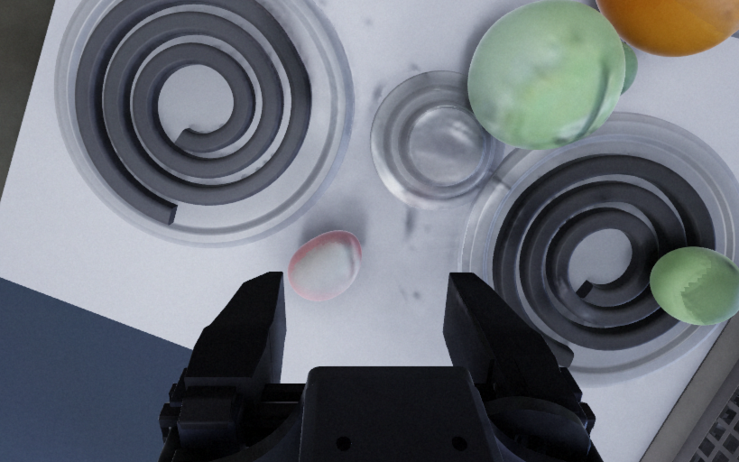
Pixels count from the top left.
The real-world distance between the green toy lime seen at column 701, row 279 and the pale green toy vegetable seen at column 536, row 78 is approximately 3.9 in.
When the pale green toy vegetable seen at column 536, row 78 and the green toy lime seen at column 701, row 279 are compared by camera distance, the farther is the green toy lime.
Seen from the camera, the point at column 553, row 131 lies at a depth of 6.1 in.
The range from the camera to the point at column 504, row 97 is 5.9 in.
In this image, the depth of the point at column 369, row 456 is roughly 2.5 in.
Measured from the camera, the point at column 145, row 101 is 6.9 in away.
The point at column 267, row 57 and the point at column 553, row 131 sit about 4.4 in from each other.
